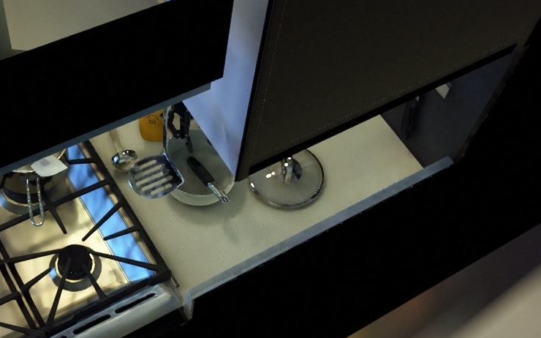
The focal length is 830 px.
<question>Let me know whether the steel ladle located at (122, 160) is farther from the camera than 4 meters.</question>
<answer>no</answer>
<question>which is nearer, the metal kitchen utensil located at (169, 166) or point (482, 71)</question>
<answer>the metal kitchen utensil located at (169, 166)</answer>
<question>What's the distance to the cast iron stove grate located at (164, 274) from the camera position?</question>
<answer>1.70 meters</answer>
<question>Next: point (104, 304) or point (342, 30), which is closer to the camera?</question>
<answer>point (342, 30)</answer>
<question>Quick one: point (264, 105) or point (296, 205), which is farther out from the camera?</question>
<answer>point (296, 205)</answer>
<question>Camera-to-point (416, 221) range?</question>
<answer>2.07 meters</answer>
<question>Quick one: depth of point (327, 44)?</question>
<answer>1.12 meters</answer>
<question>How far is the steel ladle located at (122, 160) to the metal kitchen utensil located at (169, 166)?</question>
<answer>0.44 meters</answer>
